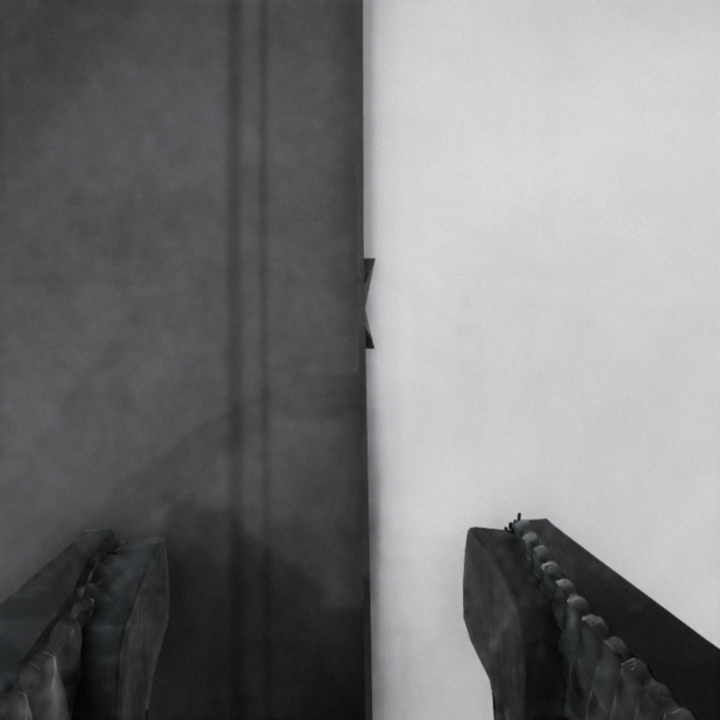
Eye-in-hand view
To grab the point at 506,42, do I steer left or right?
(A) right
(B) left
A
Please estimate how far the point at 506,42 lies ahead of the gripper tips along its pointing axis.
(A) 10 centimetres
(B) 7 centimetres
B
How far is the fingertip position from the point at 490,267?
(A) 4 centimetres
(B) 9 centimetres
(C) 3 centimetres
(D) 6 centimetres
D
The point at 109,115: lateral and vertical shift needed to align the TCP?
(A) right by 3 centimetres; up by 4 centimetres
(B) left by 3 centimetres; down by 4 centimetres
(C) right by 3 centimetres; down by 4 centimetres
(D) left by 3 centimetres; up by 4 centimetres
D
Estimate how much forward motion is left before the fingertips come level with the point at 109,115.
(A) 5 centimetres
(B) 8 centimetres
A
